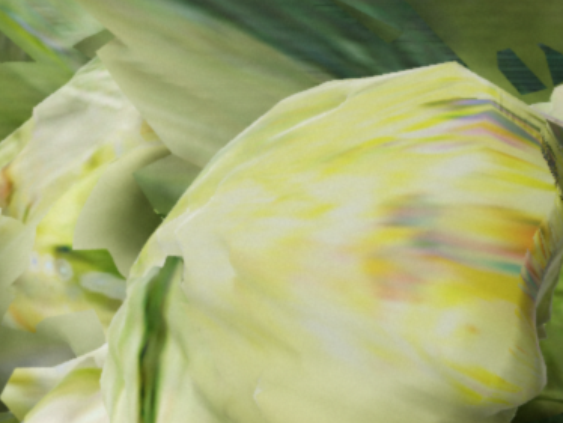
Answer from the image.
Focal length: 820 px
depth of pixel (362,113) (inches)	5.7
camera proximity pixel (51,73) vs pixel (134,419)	pixel (134,419)
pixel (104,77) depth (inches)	11.6
